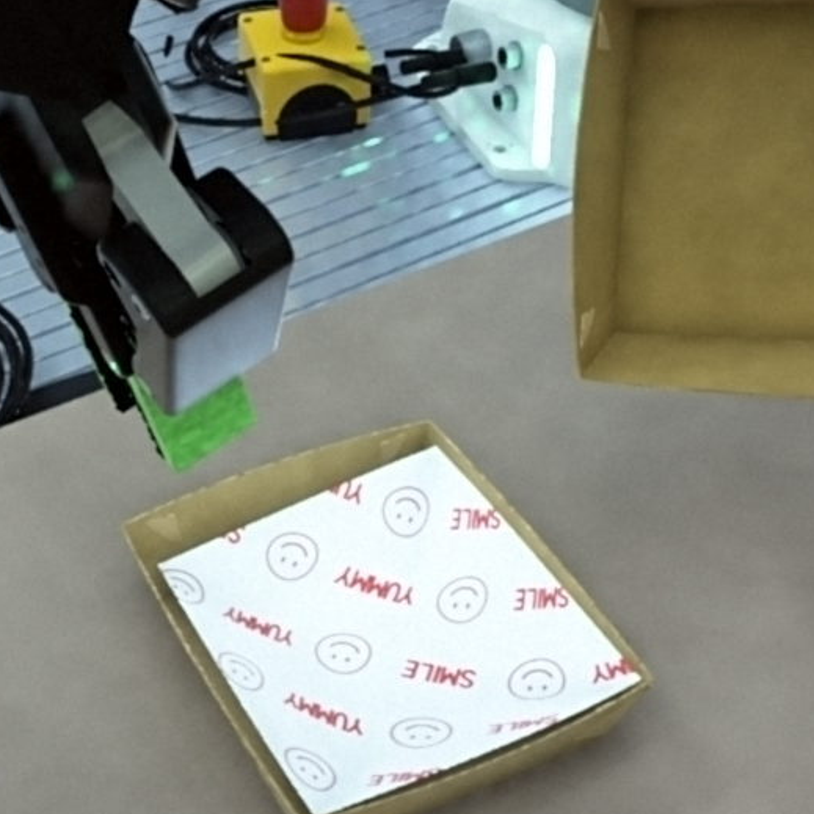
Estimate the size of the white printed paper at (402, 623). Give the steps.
True size ≈ 11.5 cm
Edges: (237, 696), (540, 563)
Size in pixels = √((540 - 237)² + (696 - 563)²) = 331 px
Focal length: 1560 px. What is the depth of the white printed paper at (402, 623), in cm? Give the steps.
Depth = focal length · true size / size in pixels = 1560 · 11.5 / 331 = 54.2 cm
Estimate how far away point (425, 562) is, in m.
0.566
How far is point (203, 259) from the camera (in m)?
0.262
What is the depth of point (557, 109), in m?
0.945
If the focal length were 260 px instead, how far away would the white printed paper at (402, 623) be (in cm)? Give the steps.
Depth = focal length · true size / size in pixels = 260 · 11.5 / 331 = 9.0 cm
